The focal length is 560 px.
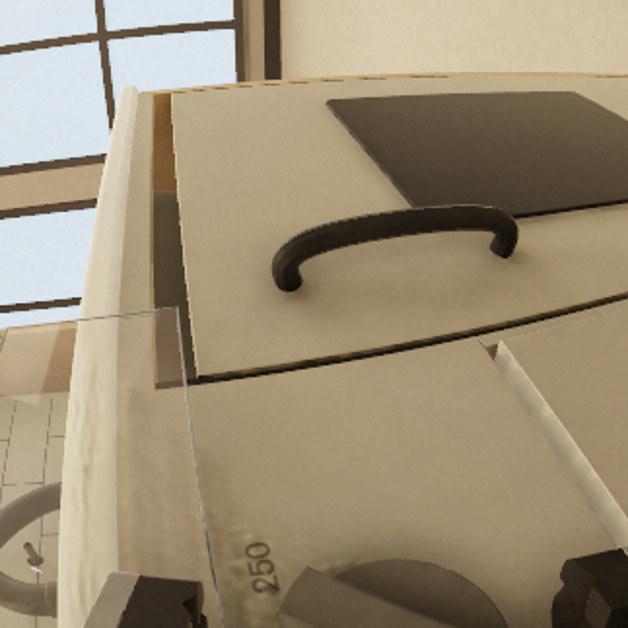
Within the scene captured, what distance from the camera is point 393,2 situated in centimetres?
142.5

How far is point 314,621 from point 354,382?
0.081 metres

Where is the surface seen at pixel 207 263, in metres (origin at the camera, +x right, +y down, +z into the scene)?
(-0.038, -0.017, 0.195)

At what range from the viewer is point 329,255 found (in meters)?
0.200

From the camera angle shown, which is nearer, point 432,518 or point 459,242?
point 432,518

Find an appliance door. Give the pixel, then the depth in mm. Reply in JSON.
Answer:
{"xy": [560, 210], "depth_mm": 226}

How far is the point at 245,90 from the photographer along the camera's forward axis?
353 millimetres

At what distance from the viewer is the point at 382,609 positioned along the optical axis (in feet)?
0.262

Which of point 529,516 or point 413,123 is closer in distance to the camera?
point 529,516

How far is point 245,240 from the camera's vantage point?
0.208 meters

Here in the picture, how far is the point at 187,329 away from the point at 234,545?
0.143 m

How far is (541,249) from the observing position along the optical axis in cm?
20.4

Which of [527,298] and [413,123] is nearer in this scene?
[527,298]

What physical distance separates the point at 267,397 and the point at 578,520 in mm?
84

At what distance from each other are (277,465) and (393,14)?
1603 millimetres

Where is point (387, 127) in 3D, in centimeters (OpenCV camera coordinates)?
(4.1, -10.1, 29.5)

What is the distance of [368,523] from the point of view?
11.9 cm

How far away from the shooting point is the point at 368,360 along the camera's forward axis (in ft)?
0.523
